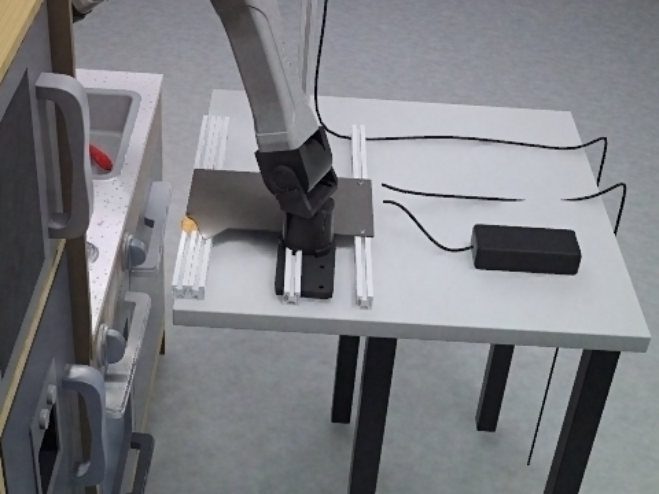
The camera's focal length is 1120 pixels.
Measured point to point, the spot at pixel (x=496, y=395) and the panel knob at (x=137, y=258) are 0.79 m apart.
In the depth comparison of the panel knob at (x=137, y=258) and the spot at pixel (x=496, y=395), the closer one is the panel knob at (x=137, y=258).
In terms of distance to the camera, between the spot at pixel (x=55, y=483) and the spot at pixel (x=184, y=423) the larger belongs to the spot at pixel (x=184, y=423).
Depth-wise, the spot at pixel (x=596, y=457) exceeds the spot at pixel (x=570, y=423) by 0.61 m.
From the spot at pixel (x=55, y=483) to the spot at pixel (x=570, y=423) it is 0.65 m.
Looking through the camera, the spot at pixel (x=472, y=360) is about 2.24 m away.
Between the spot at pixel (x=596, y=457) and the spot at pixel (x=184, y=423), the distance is 0.75 m.
